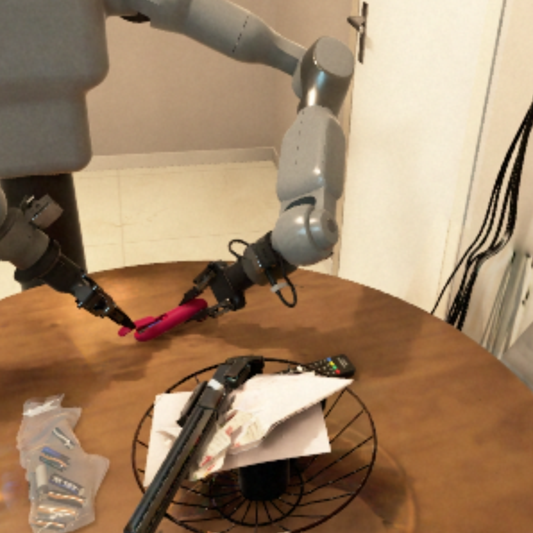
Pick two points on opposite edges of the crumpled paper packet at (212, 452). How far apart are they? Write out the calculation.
True size ≈ 10.7 cm
Endpoints: (197, 479), (240, 409)
Size in the image = √((240 − 197)² + (479 − 409)²) = 82 px
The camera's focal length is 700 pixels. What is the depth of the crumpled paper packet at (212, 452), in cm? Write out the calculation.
Depth = focal length × true size ÷ size in the image = 700 × 10.7 ÷ 82 = 91.3 cm
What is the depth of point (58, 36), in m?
1.116
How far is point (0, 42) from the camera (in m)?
1.092
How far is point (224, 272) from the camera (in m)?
1.159
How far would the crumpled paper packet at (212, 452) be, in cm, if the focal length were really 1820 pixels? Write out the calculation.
Depth = focal length × true size ÷ size in the image = 1820 × 10.7 ÷ 82 = 237.5 cm
